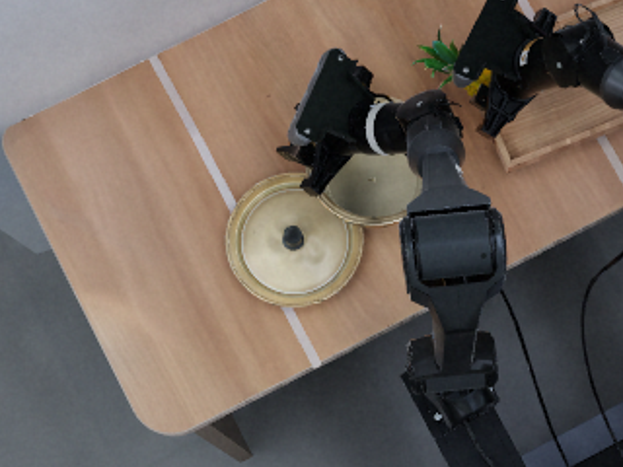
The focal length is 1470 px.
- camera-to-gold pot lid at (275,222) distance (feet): 5.9
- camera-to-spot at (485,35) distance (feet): 5.3
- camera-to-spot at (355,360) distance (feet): 8.3
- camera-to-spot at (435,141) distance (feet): 4.9
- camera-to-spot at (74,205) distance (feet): 6.1
